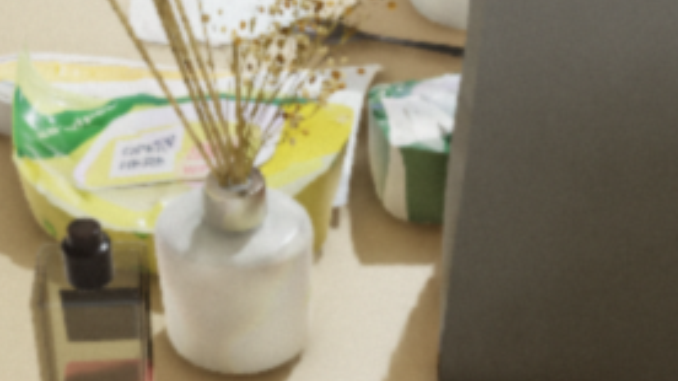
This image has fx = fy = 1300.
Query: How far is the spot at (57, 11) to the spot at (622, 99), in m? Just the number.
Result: 0.517
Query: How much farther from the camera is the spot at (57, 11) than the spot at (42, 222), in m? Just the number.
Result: 0.186
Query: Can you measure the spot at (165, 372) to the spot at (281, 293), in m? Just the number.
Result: 0.079
